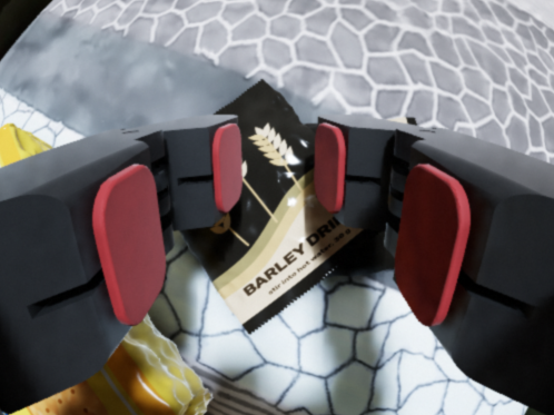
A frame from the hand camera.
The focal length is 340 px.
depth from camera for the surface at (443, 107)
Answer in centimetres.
23.2 centimetres.
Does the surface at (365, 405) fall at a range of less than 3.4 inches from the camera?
No.
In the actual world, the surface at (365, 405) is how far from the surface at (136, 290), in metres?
0.172 metres.
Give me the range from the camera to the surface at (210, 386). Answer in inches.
7.2 inches.
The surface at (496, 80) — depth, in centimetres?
24.1 centimetres.
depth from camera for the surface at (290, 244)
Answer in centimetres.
18.4 centimetres.
